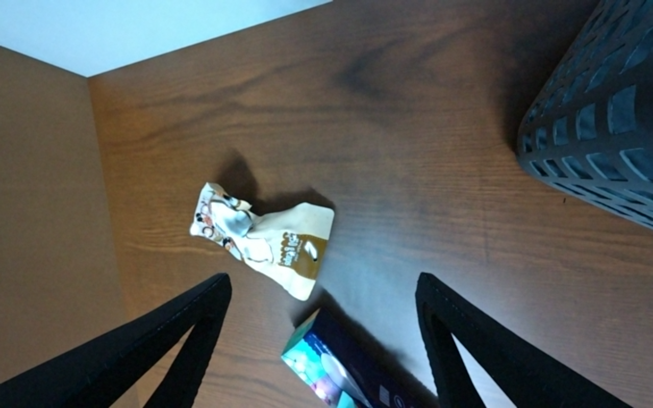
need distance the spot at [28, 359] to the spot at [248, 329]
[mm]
roughly 345 mm
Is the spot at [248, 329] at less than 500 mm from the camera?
yep
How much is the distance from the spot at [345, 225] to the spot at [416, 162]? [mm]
roughly 127 mm
